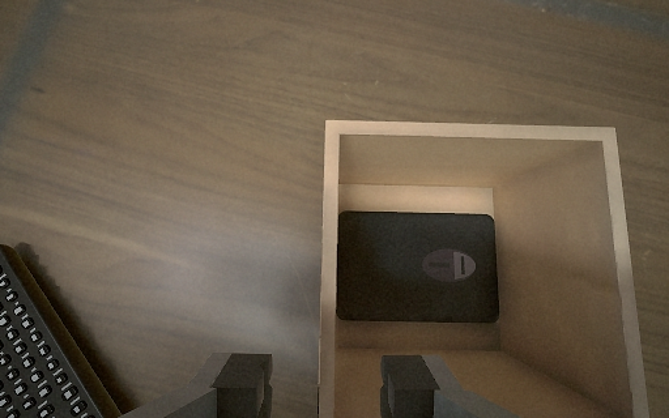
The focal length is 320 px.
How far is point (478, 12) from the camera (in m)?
0.231
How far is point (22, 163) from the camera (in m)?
0.209
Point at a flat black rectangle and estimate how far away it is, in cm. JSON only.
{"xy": [414, 278], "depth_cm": 19.3}
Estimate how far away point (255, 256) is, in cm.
20.2
